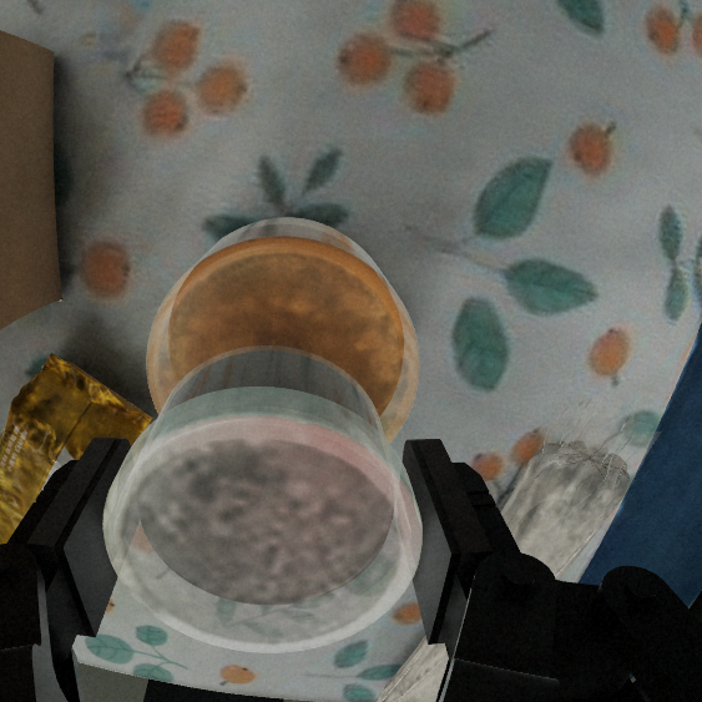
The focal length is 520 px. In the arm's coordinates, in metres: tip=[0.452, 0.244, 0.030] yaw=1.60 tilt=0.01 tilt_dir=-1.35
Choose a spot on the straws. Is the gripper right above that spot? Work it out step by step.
Straws: at (550, 509)
Going straight down, the gripper lands at: (269, 445)
Error right in the image ≈ 0.118 m
Error up in the image ≈ -0.072 m
Image right, in the arm's axes = (cos(yaw), sin(yaw)) = (cos(1.60), sin(1.60)) = (-0.029, 1.000)
Image up, in the arm's axes = (-sin(yaw), cos(yaw)) = (-1.000, -0.029)
Move = error right · image right + error up · image up = 0.118 · (-0.029, 1.000) + (-0.072) · (-1.000, -0.029) = (0.069, 0.120) m
New position = tip + move = (0.452, 0.244) + (0.069, 0.120) = (0.521, 0.364) m
Length of the move = √(0.069² + 0.120²) = 0.138 m
Lined up (within 0.02 m)? 0.138 ≥ 0.02, so no
